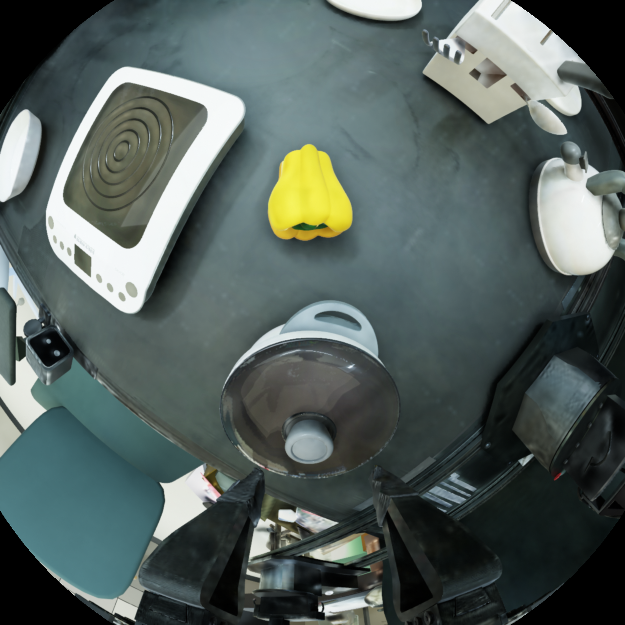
How far do you reckon the toy fork at pixel (x=449, y=58) is from the white induction cooker at pixel (x=138, y=184)? In inches, please. Use a full sentence.
The Euclidean distance from the toy fork at pixel (x=449, y=58) to the white induction cooker at pixel (x=138, y=184) measures 8.1 inches.
how far away is the white induction cooker at pixel (x=138, y=184) from the camera in this shot
In inches, please. Use a full sentence.
The distance between the lens and the white induction cooker at pixel (x=138, y=184) is 5.1 inches.
please estimate depth for the toy fork at pixel (x=449, y=58)
In inches, please. Use a full sentence.
In camera coordinates, the toy fork at pixel (x=449, y=58) has a depth of 2.9 inches.
Tell me: the pot lid at pixel (x=315, y=380) or the surface at (x=475, y=341), which is nearer the camera? Use a full sentence.
Looking at the pot lid at pixel (x=315, y=380) and the surface at (x=475, y=341), the camera sits closer to the pot lid at pixel (x=315, y=380).
Between the surface at (x=192, y=227) and the white pot at pixel (x=364, y=332), which is further from where the shot was taken? Use a full sentence.
Of the white pot at pixel (x=364, y=332) and the surface at (x=192, y=227), the one with the larger depth is the surface at (x=192, y=227).
How far is the surface at (x=477, y=479) from where the picture was taken? In inches, please. Use a full sentence.
The distance between the lens and the surface at (x=477, y=479) is 10.6 inches.
For the log: distance between the pot lid at pixel (x=315, y=380) and the white pot at pixel (x=364, y=332)? In inches, please. Use a full sentence.
distance from the pot lid at pixel (x=315, y=380) to the white pot at pixel (x=364, y=332) is roughly 1.6 inches
Between the surface at (x=450, y=491) and the surface at (x=544, y=472), what's the distance? In inches, please. Use a full sentence.
The 3D distance between the surface at (x=450, y=491) and the surface at (x=544, y=472) comes to 8.4 inches.
